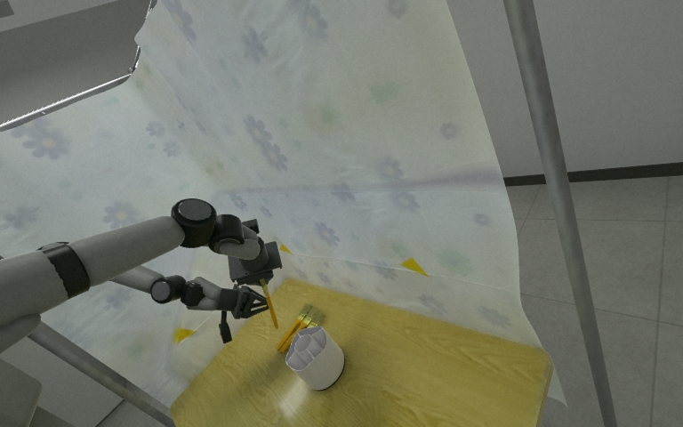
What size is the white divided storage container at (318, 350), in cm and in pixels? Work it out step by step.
Physical span ≈ 16.1 cm
Edge pixels: (294, 335), (338, 379)
Span in pixels = √((338 − 294)² + (379 − 335)²) = 62 px
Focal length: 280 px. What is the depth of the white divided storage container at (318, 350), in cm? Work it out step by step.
Depth = focal length × physical span ÷ span in pixels = 280 × 16.1 ÷ 62 = 72.7 cm
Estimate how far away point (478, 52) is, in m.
1.761
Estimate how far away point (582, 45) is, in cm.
145.9
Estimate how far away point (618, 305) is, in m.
1.203
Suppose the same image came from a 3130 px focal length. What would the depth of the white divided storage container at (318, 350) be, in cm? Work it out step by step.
Depth = focal length × physical span ÷ span in pixels = 3130 × 16.1 ÷ 62 = 812.8 cm
